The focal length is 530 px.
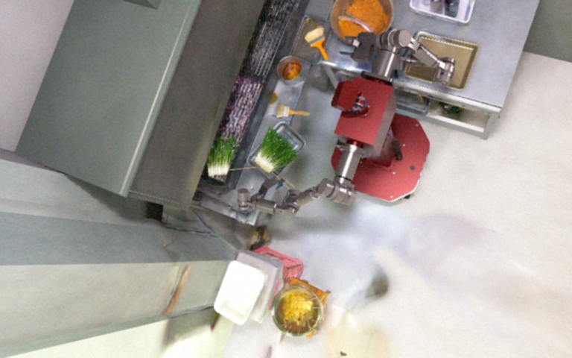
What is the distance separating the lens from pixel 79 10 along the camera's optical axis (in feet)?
6.819

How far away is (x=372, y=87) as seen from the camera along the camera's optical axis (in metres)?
2.255

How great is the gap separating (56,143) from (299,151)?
125.7 centimetres

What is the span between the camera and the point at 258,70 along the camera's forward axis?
280.5cm

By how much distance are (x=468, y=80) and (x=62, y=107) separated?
6.291ft

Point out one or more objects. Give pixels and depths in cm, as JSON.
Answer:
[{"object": "small metal tray", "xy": [307, 57], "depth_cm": 293.6}, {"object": "steel pot", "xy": [292, 69], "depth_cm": 292.3}, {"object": "green onion skewer", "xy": [285, 156], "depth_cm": 283.7}, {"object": "wooden handled brush", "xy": [287, 112], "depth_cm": 291.2}]

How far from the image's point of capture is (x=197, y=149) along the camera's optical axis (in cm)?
230.9

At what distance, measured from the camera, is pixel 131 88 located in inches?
77.38

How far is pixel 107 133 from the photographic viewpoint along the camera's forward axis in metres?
1.964

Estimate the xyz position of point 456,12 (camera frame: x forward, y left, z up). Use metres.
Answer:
(2.700, -0.865, 0.846)

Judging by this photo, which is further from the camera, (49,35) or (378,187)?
(378,187)

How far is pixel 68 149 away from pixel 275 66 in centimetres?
125.0

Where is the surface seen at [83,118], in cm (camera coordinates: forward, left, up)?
(200.2, 76.4, 22.9)

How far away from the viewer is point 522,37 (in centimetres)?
266.4

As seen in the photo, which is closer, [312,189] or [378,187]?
[312,189]

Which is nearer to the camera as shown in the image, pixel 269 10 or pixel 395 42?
pixel 395 42

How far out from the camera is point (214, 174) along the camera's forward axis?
9.120 ft

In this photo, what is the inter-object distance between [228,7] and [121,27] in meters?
0.438
